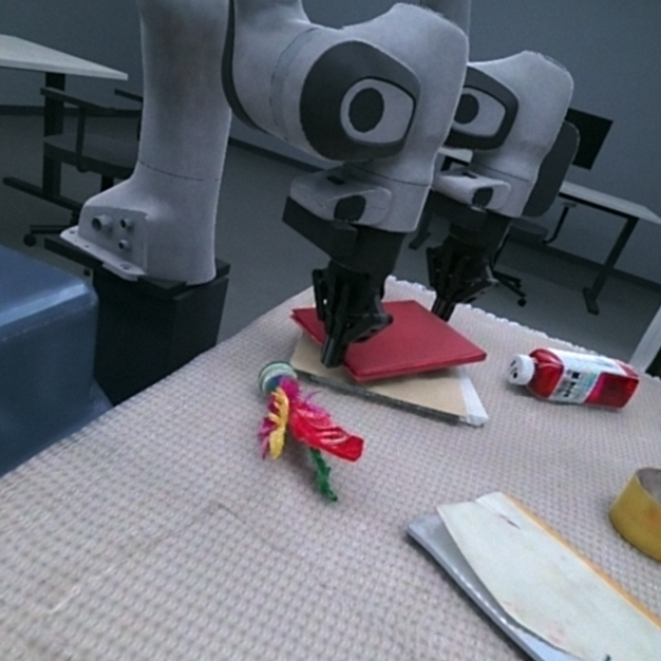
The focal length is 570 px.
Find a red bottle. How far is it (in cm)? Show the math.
Position in the image: (567, 374)
Edge pixels: (578, 403), (586, 354)
Size in the image = √((586 − 578)² + (403 − 354)²) = 50 px
Real size ≈ 7.0 cm
Distance = focal length × real size ÷ size in the image = 570 × 7.0 ÷ 50 = 79.8 cm
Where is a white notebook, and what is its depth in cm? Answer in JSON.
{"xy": [597, 652], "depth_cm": 41.8}
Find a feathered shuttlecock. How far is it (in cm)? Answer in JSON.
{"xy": [319, 426], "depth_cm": 51.4}
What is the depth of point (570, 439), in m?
0.721
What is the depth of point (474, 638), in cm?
41.1
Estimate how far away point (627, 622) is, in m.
0.453
